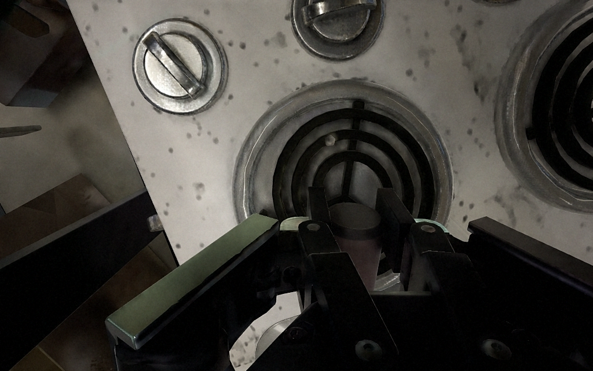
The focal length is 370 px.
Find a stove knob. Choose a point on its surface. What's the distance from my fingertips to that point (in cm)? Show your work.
Where the fingertips would meet: at (348, 203), depth ≈ 17.1 cm
Stove knob: at (183, 69), depth ≈ 19.6 cm
Ahead = object depth - fingertip depth = 19.6 - 17.1 = 2.5 cm
Right of the fingertips ≈ -8.5 cm
Down from the fingertips ≈ -7.0 cm
Total distance = √(ahead² + right² + down²) = √(2.5² + (-8.5)² + (-7.0)²) = 11.3 cm
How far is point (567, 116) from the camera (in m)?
0.204
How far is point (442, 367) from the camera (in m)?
0.074
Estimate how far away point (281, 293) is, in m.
0.127
